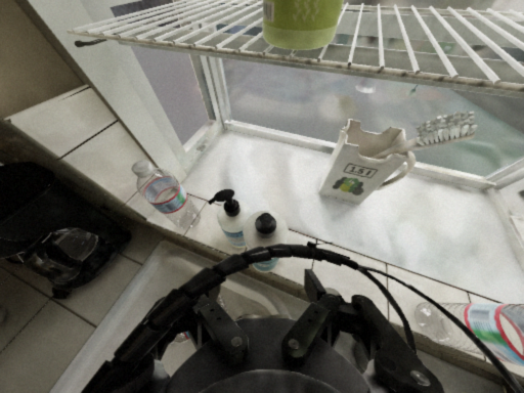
**Question:** In the end effector's frame, what displacement reaches the clear plastic bottle at pixel 153,187? A rough figure will do.
**Answer:** 0.18 meters left, 0.10 meters up, 0.09 meters forward

**Question:** Is the gripper currently to the right of the black coffee maker at pixel 46,210, so that it must move left? Return a boolean.
**Answer:** true

**Question:** How far are the pincers' tips from the dish brush at pixel 435,137? A rough figure will do.
**Answer:** 0.32 meters

**Question:** would 0.4 meters of forward travel leave the gripper short of the white jug at pixel 354,185
Return a boolean.
**Answer:** false

**Question:** wrist camera: gripper needs up or down to point at the black coffee maker at pixel 46,210?
**Answer:** up

**Question:** Compute the x-y correction (tool frame, no approach) needed to point the gripper at the white jug at pixel 354,185. A rough figure will do.
**Answer:** 0.22 meters right, 0.10 meters up

**Question:** by how far is the spot at pixel 230,161 above or below the gripper axis in the wrist cam image
A rough figure will do.
**Answer:** 0.19 meters up

